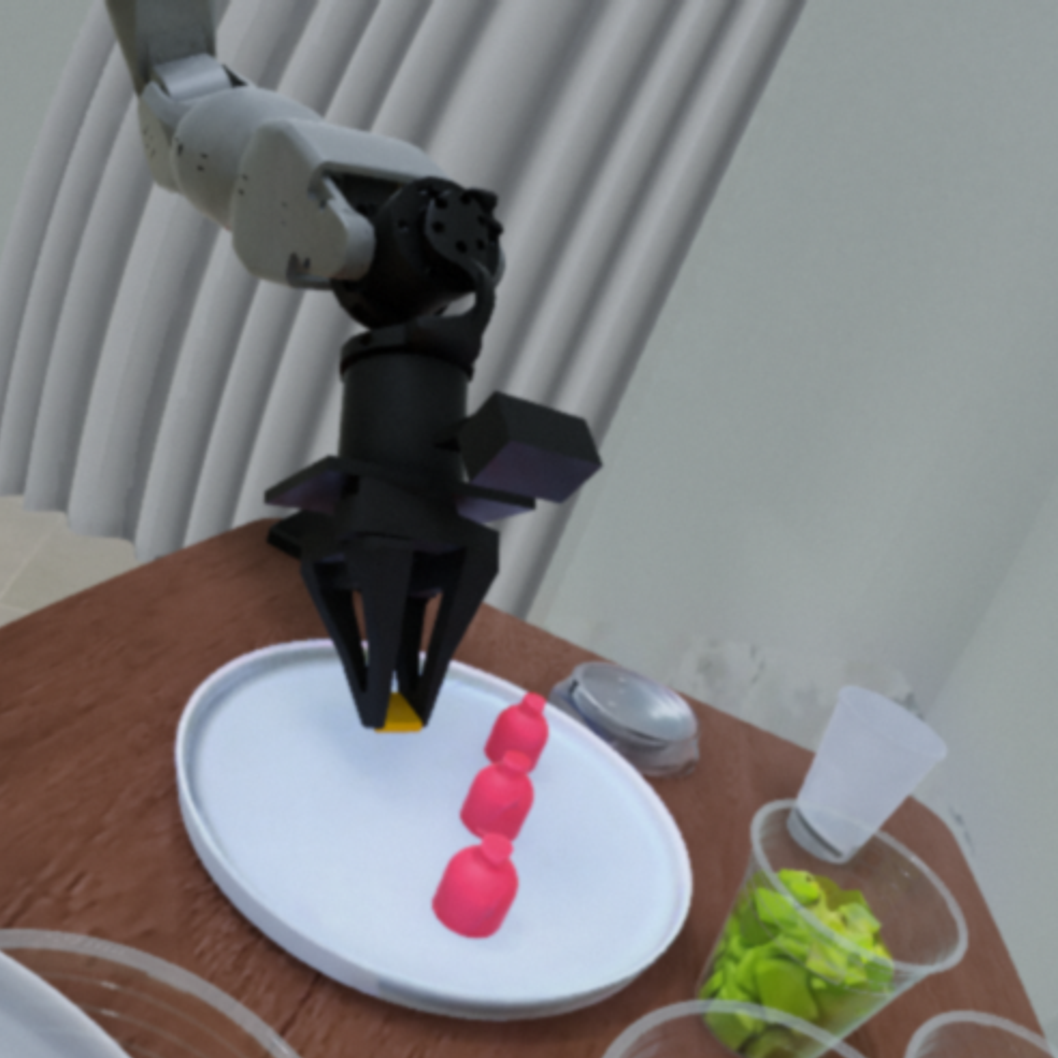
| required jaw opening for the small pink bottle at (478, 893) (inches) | 1.1 |
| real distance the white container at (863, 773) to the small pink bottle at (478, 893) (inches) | 10.0 |
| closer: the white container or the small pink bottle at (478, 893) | small pink bottle |
